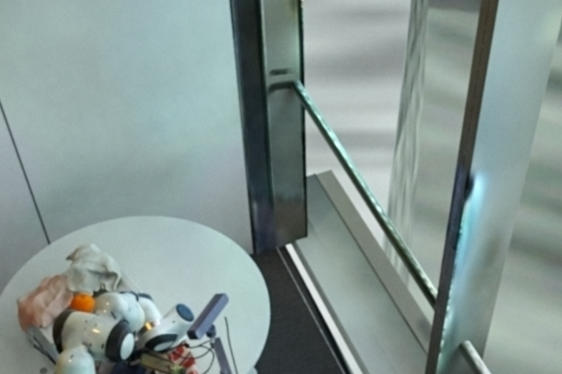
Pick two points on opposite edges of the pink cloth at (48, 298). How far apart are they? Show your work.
Real size ≈ 22.0 cm
Opposite edges: (19, 324), (66, 283)
Apparent size = sqrt((66 - 19)^2 + (324 - 283)^2) = 62 px
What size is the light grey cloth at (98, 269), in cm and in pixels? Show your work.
Real size ≈ 18.0 cm
Opposite edges: (66, 271), (120, 268)
Apparent size = sqrt((120 - 66)^2 + (271 - 268)^2) = 54 px
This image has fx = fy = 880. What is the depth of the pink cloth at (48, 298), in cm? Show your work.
Depth = focal length * real size / apparent size = 880 * 22.0 / 62 = 312.3 cm
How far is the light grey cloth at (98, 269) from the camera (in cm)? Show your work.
Depth = focal length * real size / apparent size = 880 * 18.0 / 54 = 293.3 cm
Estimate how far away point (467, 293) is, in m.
2.473
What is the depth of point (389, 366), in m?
3.718
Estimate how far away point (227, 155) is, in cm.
375.4
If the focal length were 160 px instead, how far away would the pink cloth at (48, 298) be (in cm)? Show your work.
Depth = focal length * real size / apparent size = 160 * 22.0 / 62 = 56.8 cm
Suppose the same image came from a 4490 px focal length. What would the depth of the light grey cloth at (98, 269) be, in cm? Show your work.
Depth = focal length * real size / apparent size = 4490 * 18.0 / 54 = 1496.7 cm
